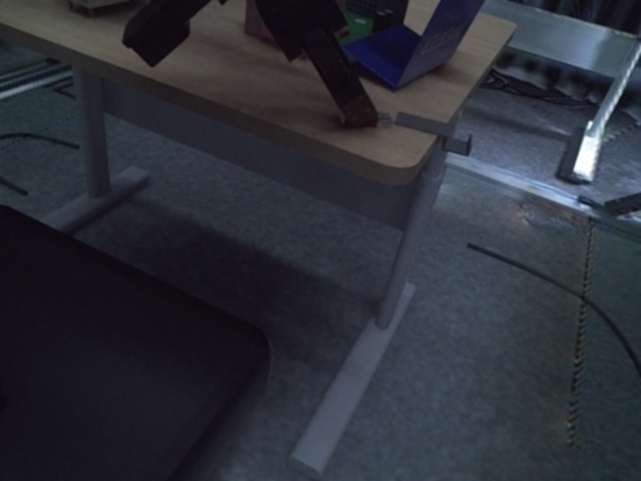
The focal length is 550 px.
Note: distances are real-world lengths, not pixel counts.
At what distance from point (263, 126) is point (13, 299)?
498mm

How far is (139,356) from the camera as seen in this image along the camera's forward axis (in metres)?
0.718

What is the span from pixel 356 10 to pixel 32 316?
600mm

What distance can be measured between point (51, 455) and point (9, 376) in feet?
0.425

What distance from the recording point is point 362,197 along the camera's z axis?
1.016m

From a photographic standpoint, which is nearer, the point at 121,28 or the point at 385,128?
the point at 385,128

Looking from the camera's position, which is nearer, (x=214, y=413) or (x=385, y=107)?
(x=385, y=107)

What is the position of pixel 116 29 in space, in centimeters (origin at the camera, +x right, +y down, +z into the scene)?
(-22.3, -23.1, 59.8)

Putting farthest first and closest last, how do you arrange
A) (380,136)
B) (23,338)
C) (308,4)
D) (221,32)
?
(23,338)
(221,32)
(380,136)
(308,4)

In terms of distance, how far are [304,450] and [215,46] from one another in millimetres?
605

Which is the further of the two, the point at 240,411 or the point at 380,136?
the point at 240,411

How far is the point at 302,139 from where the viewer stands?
47.7 cm

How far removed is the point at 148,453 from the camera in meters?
0.616

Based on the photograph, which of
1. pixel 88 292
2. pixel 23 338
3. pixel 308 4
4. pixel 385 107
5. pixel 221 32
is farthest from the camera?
pixel 88 292

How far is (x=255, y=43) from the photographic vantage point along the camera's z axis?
0.632m

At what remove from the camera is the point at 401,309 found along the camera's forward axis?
1139 millimetres

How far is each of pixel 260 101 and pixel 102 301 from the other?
0.429 meters

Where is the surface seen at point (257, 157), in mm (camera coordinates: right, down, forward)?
(-124, -163, 1074)

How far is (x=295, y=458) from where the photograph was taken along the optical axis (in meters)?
0.842

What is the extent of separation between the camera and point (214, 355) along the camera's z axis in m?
0.737

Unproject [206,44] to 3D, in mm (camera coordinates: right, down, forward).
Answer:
(-126, -217, 604)

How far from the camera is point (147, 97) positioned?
1.117m

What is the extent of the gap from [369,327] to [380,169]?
667 millimetres
